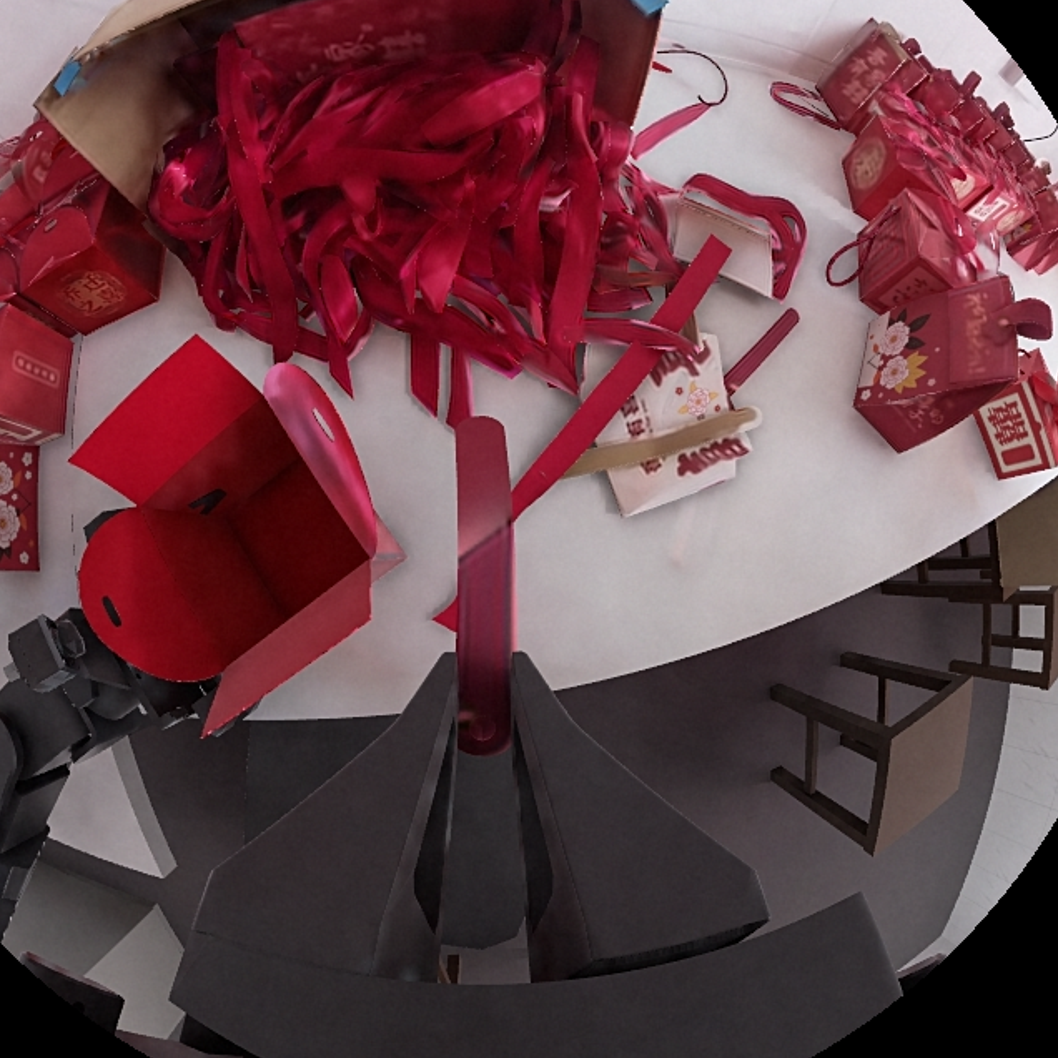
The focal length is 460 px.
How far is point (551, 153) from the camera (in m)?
0.23
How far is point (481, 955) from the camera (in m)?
0.81
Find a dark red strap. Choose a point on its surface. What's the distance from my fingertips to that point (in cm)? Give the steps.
Where the fingertips would meet: at (484, 670), depth ≈ 10.3 cm
Dark red strap: at (484, 464), depth ≈ 13.3 cm
Ahead = object depth - fingertip depth = 13.3 - 10.3 = 3.0 cm
Right of the fingertips ≈ 0.0 cm
Down from the fingertips ≈ -4.9 cm
Distance = √(ahead² + right² + down²) = √(3.0² + 0.0² + (-4.9)²) = 5.7 cm
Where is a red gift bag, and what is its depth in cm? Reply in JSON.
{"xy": [902, 386], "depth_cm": 24.0}
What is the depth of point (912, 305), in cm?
24.8
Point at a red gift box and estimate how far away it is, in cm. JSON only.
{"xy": [235, 581], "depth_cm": 24.0}
